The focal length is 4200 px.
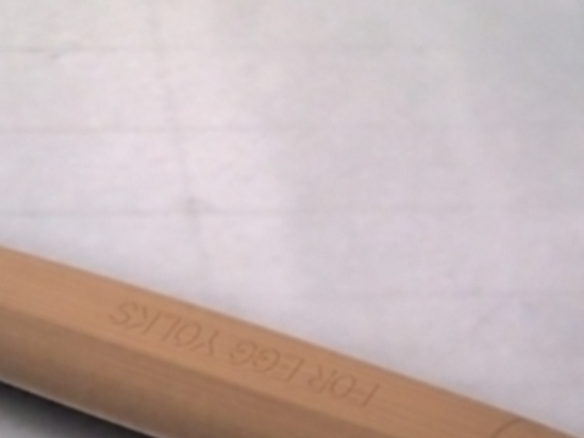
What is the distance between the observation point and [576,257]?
624 mm

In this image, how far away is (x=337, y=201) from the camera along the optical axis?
0.63 m

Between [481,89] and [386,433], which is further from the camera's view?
[481,89]

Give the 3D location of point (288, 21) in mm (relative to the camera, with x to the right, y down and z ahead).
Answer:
(0, -31, 660)

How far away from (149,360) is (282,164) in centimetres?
7.0

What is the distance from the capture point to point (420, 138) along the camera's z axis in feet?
2.10

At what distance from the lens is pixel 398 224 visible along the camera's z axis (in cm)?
62.5

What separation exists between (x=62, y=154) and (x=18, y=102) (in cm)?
1.4

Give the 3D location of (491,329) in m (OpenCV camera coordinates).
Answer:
(0.029, 0.016, 0.610)

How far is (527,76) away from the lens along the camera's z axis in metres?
0.66

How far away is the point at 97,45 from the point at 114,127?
0.02m

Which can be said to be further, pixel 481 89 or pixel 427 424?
pixel 481 89

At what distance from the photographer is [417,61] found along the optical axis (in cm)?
65.6

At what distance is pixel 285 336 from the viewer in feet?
1.90

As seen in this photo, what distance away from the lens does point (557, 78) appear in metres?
0.66

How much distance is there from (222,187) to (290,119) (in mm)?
20

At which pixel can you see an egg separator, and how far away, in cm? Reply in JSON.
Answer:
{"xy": [302, 420], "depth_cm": 56.5}

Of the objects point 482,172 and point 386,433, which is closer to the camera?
point 386,433
